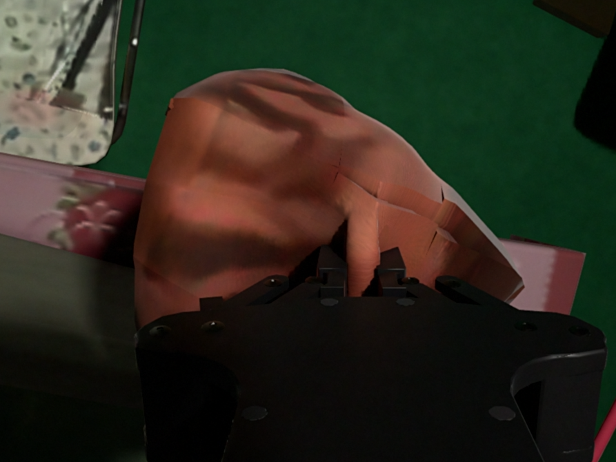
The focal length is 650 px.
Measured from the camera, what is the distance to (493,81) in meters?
1.34

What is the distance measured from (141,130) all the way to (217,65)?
0.620 ft

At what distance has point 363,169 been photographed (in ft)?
0.60

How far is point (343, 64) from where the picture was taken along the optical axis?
128.6 cm

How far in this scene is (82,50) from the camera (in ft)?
1.85

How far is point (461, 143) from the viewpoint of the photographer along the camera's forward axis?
52.87 inches

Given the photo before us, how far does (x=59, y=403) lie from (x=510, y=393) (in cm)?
52.4

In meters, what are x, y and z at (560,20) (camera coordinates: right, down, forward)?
(0.533, -0.445, 1.347)

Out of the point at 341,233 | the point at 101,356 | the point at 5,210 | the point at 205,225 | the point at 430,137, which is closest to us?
the point at 341,233

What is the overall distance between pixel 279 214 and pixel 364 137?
0.04 meters

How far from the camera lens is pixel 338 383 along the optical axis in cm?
10.4

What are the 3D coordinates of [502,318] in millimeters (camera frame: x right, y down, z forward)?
(38, 17, 126)

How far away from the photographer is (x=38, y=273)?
1.412ft

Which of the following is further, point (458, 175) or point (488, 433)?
point (458, 175)

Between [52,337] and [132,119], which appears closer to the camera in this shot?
[52,337]

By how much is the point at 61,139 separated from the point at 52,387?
355mm

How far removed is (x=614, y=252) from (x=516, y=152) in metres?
0.33

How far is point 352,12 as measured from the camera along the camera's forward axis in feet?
4.19

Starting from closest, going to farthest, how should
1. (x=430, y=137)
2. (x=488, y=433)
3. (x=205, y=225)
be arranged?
(x=488, y=433)
(x=205, y=225)
(x=430, y=137)

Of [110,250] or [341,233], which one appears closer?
[341,233]

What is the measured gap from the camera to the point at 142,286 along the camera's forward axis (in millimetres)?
207

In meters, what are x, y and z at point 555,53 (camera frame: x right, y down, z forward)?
(0.525, -0.377, 1.354)

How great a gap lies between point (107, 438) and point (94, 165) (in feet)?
2.52
